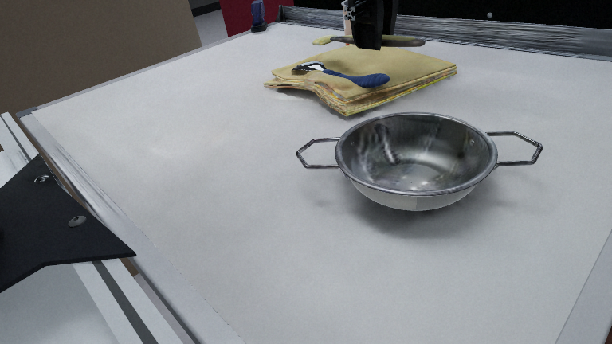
which farther the slender utensil at <394, 41> vs the spot at pixel <357, 322> ... the slender utensil at <394, 41>
distance from camera to the blue-handled spoon at <374, 80> ... 34 centimeters
the silver metal bowl at <411, 166> range from camera ... 27 centimeters
the spot at pixel <386, 232> depth (from camera) ... 22 centimeters
line length the blue-handled spoon at <374, 80> to the spot at pixel <357, 322> ... 23 centimeters
distance from the spot at pixel <386, 232> to the silver metal bowl at <411, 166> ... 7 centimeters
the spot at pixel <280, 33> vs the spot at pixel <378, 240> nearer ... the spot at pixel <378, 240>
